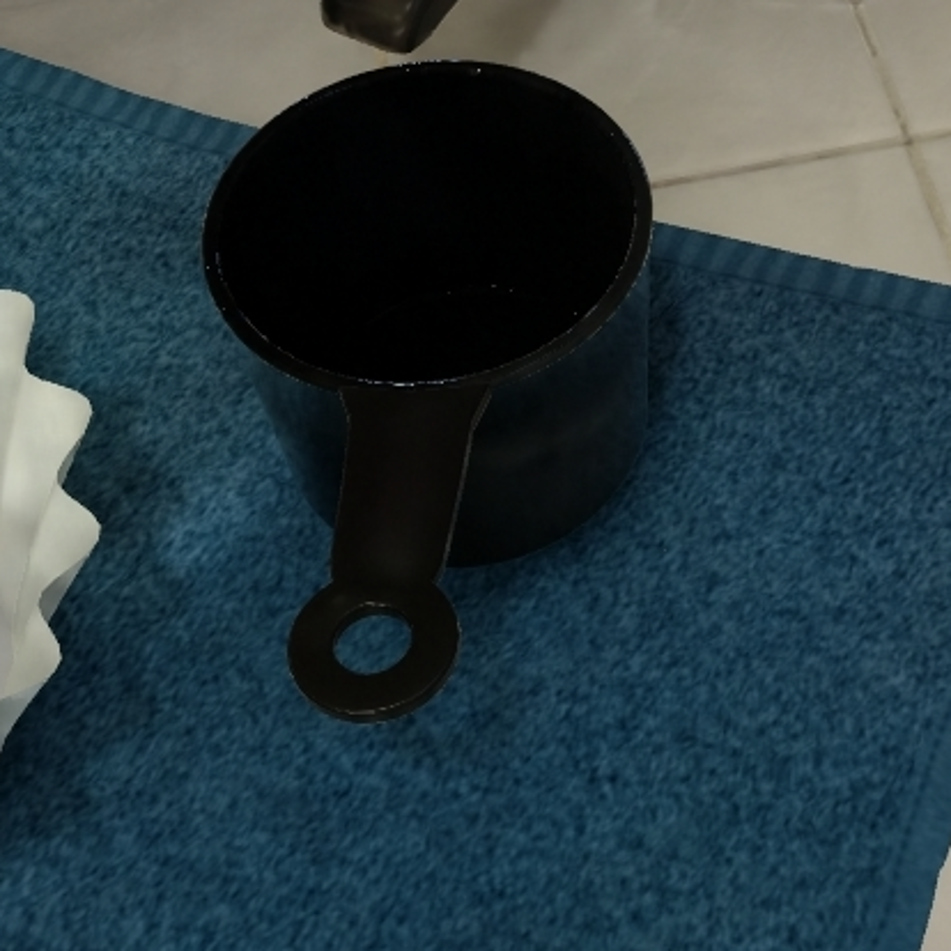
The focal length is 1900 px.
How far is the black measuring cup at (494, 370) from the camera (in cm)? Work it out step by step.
Physical span: about 6.7 cm
Edges: (268, 419), (647, 338)
Span in pixels = sqrt((647 - 268)^2 + (419 - 338)^2) = 388 px
Depth = focal length * physical span / span in pixels = 1900 * 6.7 / 388 = 32.8 cm
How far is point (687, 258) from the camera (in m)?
0.400
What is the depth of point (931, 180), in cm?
41.0
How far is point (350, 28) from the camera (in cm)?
38.2
